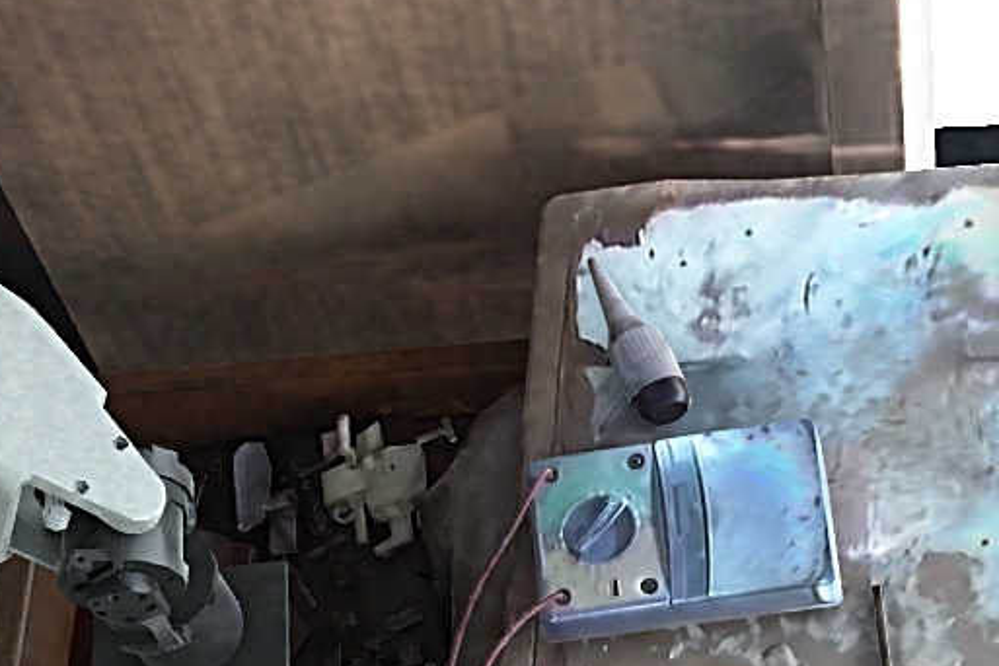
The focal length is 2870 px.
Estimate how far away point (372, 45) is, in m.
1.53
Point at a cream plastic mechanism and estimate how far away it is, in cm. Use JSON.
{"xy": [384, 476], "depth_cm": 160.9}
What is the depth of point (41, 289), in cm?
252.4
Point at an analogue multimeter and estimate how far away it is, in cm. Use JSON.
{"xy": [641, 503], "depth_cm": 141.9}
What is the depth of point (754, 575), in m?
1.39
